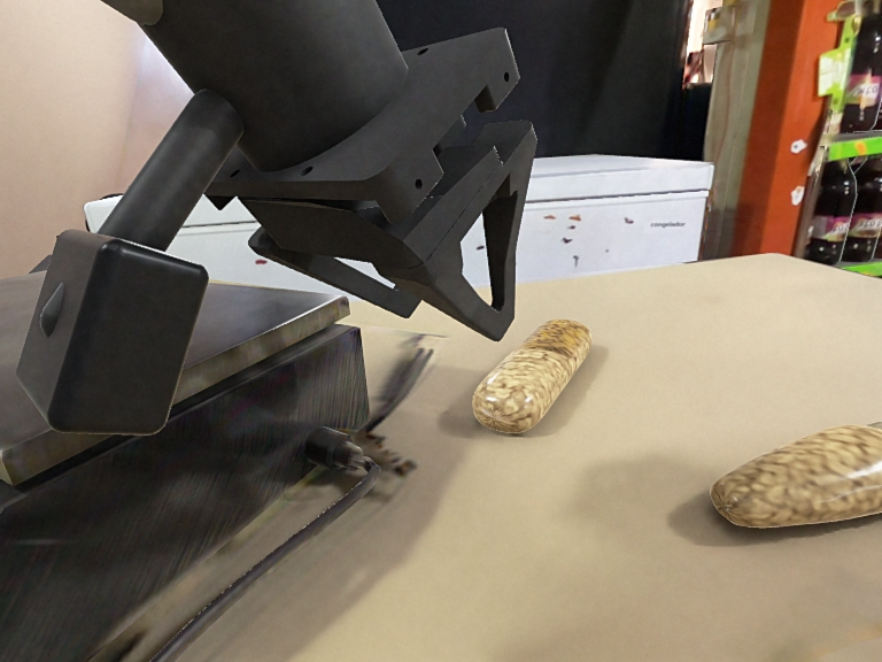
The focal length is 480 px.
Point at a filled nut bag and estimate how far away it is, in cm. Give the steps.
Position in the image: (546, 362)
Endpoints: (511, 352), (556, 398)
Size in pixels = √((556 − 511)² + (398 − 352)²) = 64 px
Actual size ≈ 4.9 cm
Depth = focal length × actual size / size in pixels = 480 × 4.9 / 64 = 36.8 cm
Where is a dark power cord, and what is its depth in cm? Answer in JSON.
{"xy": [270, 562], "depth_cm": 19.4}
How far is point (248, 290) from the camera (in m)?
0.313
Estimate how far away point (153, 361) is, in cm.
10.6
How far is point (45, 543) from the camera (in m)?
0.162
